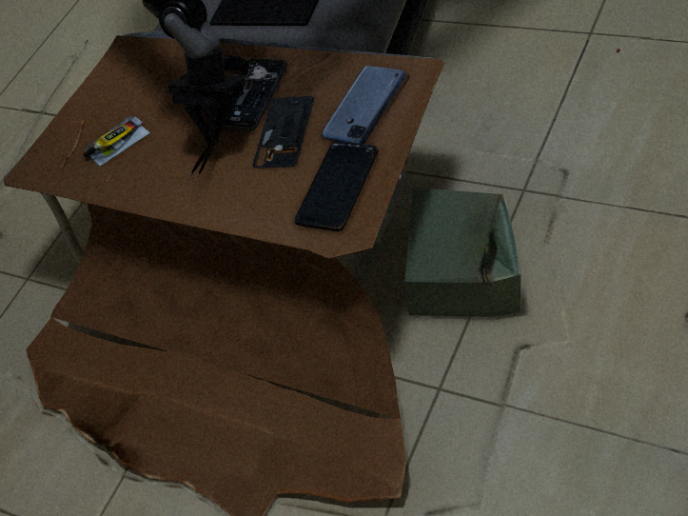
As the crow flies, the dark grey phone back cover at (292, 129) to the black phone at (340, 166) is 0.13 metres.
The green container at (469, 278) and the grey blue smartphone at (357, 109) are 0.31 metres apart.
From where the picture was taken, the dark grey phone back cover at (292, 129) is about 1.64 metres away.
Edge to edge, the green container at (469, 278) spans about 0.16 metres.
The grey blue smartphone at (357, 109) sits 1.62 metres from the camera.
